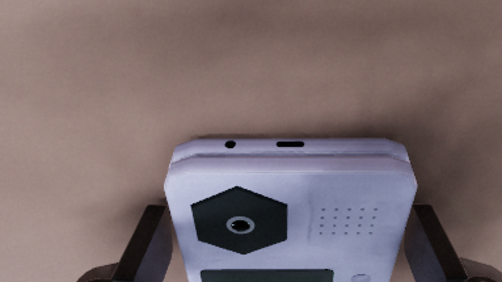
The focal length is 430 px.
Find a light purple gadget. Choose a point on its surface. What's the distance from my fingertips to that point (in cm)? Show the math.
Where the fingertips would meet: pixel (288, 206), depth ≈ 16.9 cm
Light purple gadget: pixel (334, 219), depth ≈ 13.4 cm
Ahead = object depth - fingertip depth = 13.4 - 16.9 = -3.5 cm
Right of the fingertips ≈ 1.4 cm
Down from the fingertips ≈ -0.2 cm
Distance = √(ahead² + right² + down²) = √((-3.5)² + 1.4² + (-0.2)²) = 3.8 cm
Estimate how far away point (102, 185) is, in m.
0.148
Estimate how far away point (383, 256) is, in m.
0.147
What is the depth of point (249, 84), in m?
0.122
